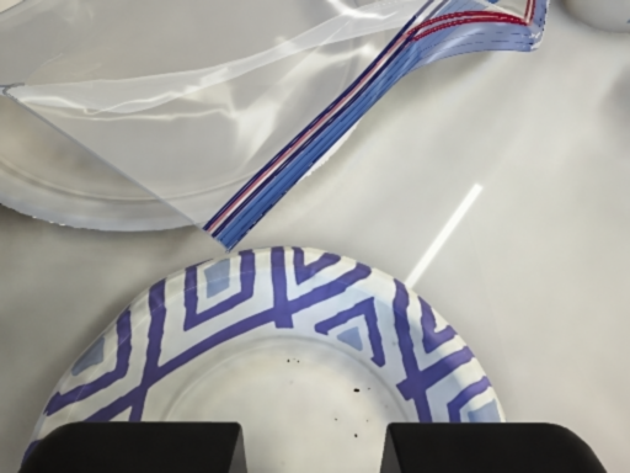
What's the camera's distance to the point at <486, 458>? Reply in plain English. Answer: Close to 4.7 cm.
From where this photo was taken, how far away is the point at <415, 391>? Reply in plain English. Answer: That's 18.6 cm.
Depth reading at the point at <51, 173>? Reply in plain English. Answer: The point at <51, 173> sits about 22.8 cm away.
Range to the point at <617, 436>? Reply in plain English. Answer: 19.8 cm or so.
Is the camera more than 14 cm away from the point at <15, 195>? Write 1 for yes and 0 for no. Answer: 1
What distance separates the point at <486, 458> from the point at <309, 218>? Reply in plain English. Answer: The distance is about 19.0 cm.
What's the camera's distance to the point at <1, 453>? Reply in plain English. Answer: Estimated at 18.7 cm.
Looking at this photo, what's the depth of the point at <309, 218>? Reply in plain English. Answer: Looks like 23.5 cm.
